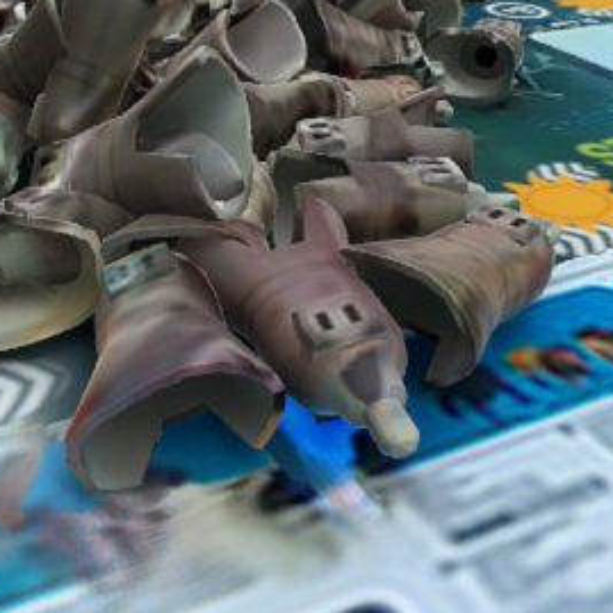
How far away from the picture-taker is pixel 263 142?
0.18 meters

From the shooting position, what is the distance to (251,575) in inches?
3.90

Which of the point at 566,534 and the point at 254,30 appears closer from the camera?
the point at 566,534

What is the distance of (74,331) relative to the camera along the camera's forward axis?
0.460 feet

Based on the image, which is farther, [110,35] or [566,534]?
[110,35]

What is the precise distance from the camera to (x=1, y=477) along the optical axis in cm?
11.0

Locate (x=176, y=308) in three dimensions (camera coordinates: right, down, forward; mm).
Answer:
(-19, 0, 117)

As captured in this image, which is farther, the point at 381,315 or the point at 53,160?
the point at 53,160

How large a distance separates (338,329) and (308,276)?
0.043 feet

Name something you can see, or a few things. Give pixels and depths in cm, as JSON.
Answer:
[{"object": "hollow toy component", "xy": [176, 347], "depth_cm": 10.6}]

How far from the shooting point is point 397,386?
113 millimetres

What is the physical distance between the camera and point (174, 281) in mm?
123

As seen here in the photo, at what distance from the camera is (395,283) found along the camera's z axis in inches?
5.72

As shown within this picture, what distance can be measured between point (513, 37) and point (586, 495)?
178 millimetres

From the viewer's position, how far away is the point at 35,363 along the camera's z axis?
0.433 feet

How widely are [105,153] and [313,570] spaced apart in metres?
0.08

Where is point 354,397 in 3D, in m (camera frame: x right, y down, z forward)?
(0.006, 0.013, 0.112)

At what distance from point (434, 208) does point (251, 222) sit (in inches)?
1.45
